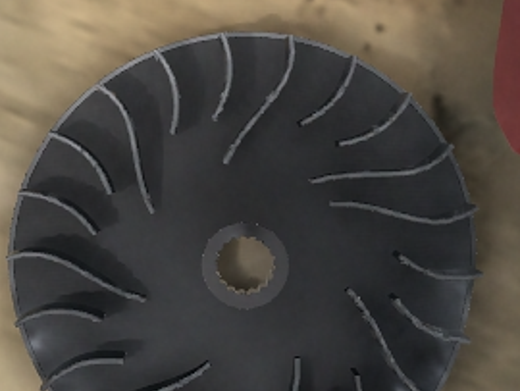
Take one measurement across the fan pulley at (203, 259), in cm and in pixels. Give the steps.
Actual span: about 12.3 cm
Edge pixels: (11, 220), (467, 314)
Span in pixels = sqrt((467 - 11)^2 + (314 - 220)^2) = 466 px
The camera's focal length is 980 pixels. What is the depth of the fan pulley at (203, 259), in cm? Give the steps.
Depth = focal length * actual span / span in pixels = 980 * 12.3 / 466 = 25.9 cm
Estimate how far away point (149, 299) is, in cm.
26.2
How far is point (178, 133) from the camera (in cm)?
26.1
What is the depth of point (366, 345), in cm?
25.9
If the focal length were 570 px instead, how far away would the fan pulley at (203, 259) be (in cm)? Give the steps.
Depth = focal length * actual span / span in pixels = 570 * 12.3 / 466 = 15.0 cm
